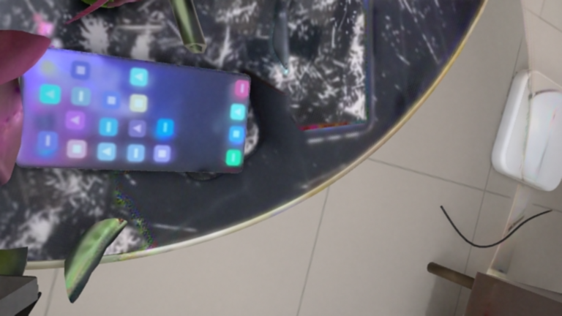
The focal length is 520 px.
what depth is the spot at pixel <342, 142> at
40.6 cm
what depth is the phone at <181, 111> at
32.6 cm
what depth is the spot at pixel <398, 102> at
43.1 cm
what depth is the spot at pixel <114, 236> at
27.0 cm
